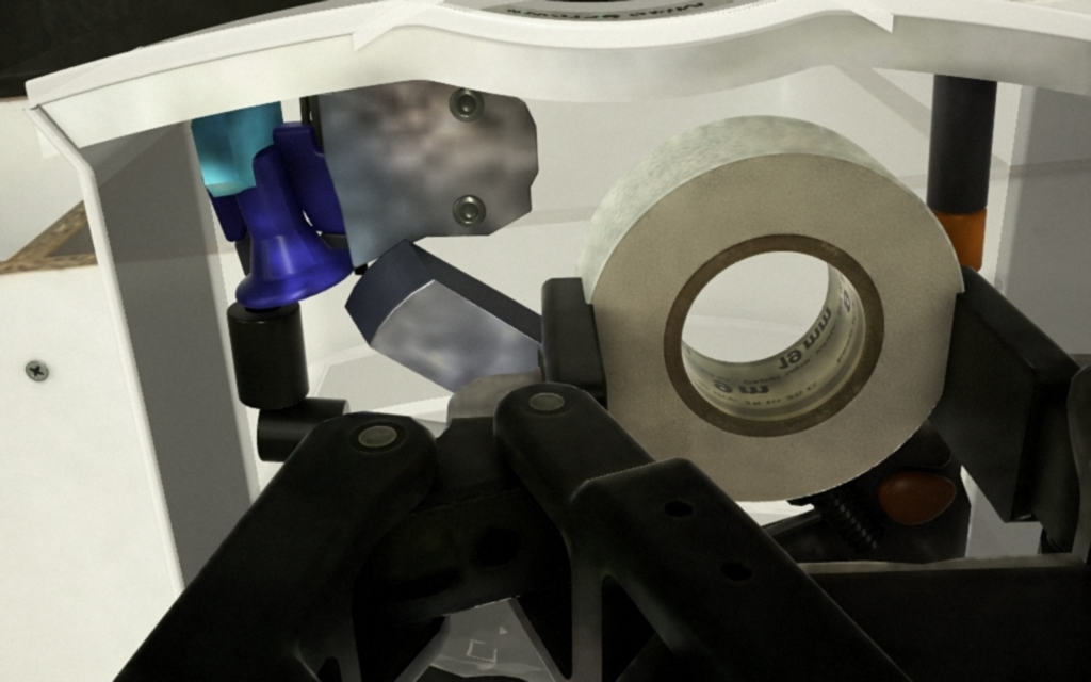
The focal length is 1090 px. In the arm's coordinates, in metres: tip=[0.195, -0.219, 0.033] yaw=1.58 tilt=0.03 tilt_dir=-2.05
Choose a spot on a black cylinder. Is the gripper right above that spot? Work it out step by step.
Black cylinder: at (273, 375)
Spot straight below the gripper: (715, 245)
Offset right in the image ≈ -0.082 m
Offset up in the image ≈ -0.017 m
Image right, in the arm's axes = (cos(yaw), sin(yaw)) = (cos(1.58), sin(1.58)) = (-0.009, 1.000)
Image up, in the arm's axes = (-sin(yaw), cos(yaw)) = (-1.000, -0.009)
Move = offset right · image right + offset up · image up = -0.082 · (-0.009, 1.000) + (-0.017) · (-1.000, -0.009) = (0.018, -0.082) m
New position = tip + move = (0.195, -0.219) + (0.018, -0.082) = (0.213, -0.301) m
Distance to move = √(0.018² + (-0.082)²) = 0.084 m
Lined up (within 0.02 m)? 0.084 ≥ 0.02, so no
